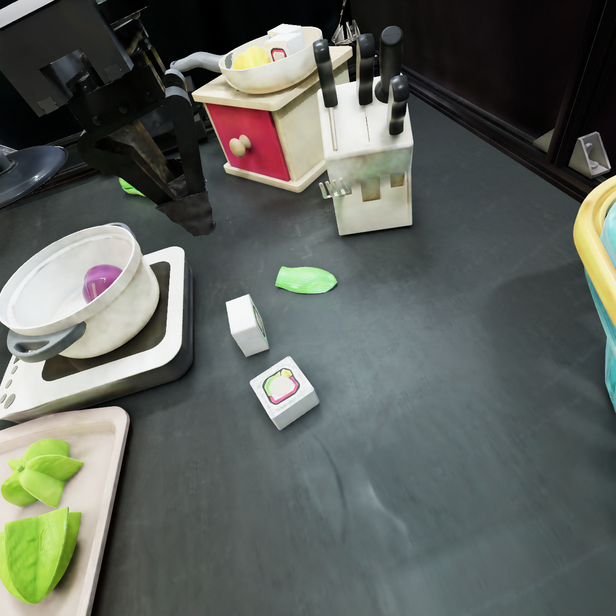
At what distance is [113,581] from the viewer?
9.07 inches

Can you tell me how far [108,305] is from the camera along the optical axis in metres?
0.277

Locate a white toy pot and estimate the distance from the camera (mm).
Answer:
[35,302], 324 mm

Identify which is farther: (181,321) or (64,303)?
(64,303)

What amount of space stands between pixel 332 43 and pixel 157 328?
29.12 inches

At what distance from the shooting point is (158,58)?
0.201m

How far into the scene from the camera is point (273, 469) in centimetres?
25.3

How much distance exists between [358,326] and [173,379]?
16.4 cm

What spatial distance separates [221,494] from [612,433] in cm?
25.1

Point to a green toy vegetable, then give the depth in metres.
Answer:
[313, 279], 0.350 metres

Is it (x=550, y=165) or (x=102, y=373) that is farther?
(x=550, y=165)

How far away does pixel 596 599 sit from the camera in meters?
0.179

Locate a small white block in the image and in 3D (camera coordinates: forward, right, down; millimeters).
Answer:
[247,340], at (300, -50, 26)

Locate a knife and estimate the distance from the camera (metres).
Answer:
[400, 91], 0.237 metres

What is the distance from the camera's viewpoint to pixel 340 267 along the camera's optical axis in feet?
1.190

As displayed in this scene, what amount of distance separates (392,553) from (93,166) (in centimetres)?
25.4

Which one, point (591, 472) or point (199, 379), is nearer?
point (591, 472)

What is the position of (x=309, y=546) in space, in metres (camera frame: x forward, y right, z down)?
(0.219, 0.001, 0.143)

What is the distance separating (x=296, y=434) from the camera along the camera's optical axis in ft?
0.869

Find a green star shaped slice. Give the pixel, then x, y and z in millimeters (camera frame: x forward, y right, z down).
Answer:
(46,483), at (263, -187, 126)

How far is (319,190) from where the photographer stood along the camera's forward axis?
45.7cm

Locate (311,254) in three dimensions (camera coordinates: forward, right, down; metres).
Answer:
(0.384, 0.004, -0.056)
